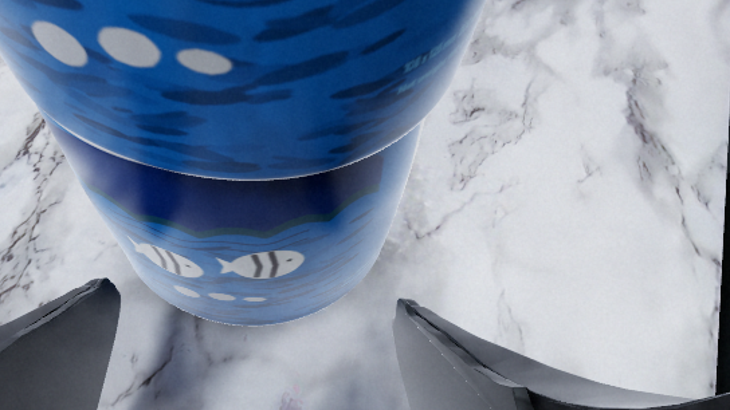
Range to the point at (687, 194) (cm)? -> ~25 centimeters
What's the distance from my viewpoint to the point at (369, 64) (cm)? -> ~8 centimeters
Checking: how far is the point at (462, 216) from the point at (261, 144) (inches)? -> ~6 inches
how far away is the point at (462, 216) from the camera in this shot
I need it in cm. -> ~22 centimeters
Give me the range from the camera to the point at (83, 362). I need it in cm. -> ~11 centimeters
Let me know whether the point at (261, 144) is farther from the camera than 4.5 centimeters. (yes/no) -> yes
